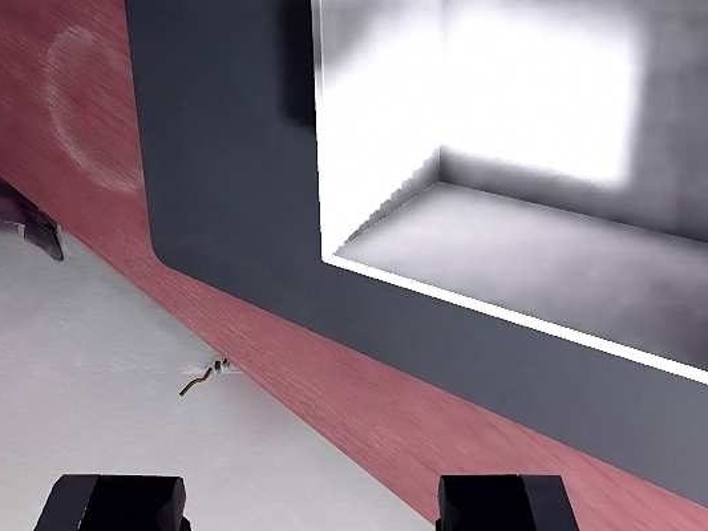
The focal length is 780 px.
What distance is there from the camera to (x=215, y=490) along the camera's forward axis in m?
0.351

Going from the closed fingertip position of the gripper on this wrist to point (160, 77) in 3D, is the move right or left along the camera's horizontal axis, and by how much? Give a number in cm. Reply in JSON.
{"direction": "left", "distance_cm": 7.4}

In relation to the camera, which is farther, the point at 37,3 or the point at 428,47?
the point at 37,3

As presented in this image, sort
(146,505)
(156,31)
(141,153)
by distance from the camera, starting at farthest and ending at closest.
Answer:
1. (141,153)
2. (156,31)
3. (146,505)

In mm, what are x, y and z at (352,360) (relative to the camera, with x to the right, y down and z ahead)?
(-1, 40, 325)

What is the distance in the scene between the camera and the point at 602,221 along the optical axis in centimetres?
22.9

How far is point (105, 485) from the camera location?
0.092 meters

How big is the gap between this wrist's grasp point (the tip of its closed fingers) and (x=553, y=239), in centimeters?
13.8

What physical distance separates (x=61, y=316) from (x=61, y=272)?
33 mm

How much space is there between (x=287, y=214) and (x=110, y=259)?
0.135m

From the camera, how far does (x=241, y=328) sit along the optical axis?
1.181 feet

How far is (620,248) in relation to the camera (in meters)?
0.214

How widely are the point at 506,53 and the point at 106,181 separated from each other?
221mm

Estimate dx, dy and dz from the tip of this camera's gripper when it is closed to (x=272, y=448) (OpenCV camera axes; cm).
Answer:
(-3.4, 5.7, 27.5)

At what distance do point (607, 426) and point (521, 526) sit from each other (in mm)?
189

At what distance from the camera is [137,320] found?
41.3cm

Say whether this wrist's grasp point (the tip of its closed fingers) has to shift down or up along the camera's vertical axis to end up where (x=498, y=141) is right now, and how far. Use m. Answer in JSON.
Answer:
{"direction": "up", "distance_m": 0.069}

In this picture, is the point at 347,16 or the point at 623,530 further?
the point at 623,530

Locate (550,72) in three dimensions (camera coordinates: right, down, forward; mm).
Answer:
(56, -55, 221)

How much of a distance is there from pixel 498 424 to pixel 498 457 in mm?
16

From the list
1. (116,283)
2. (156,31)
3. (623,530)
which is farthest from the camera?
(116,283)

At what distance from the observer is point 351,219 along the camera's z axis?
220mm

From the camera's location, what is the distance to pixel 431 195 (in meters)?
0.248

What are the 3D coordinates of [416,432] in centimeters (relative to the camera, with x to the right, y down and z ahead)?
(2.6, 6.8, 32.0)

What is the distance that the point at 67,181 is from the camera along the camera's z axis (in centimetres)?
39.3

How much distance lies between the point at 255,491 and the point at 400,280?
19.0cm

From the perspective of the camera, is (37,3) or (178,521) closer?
(178,521)
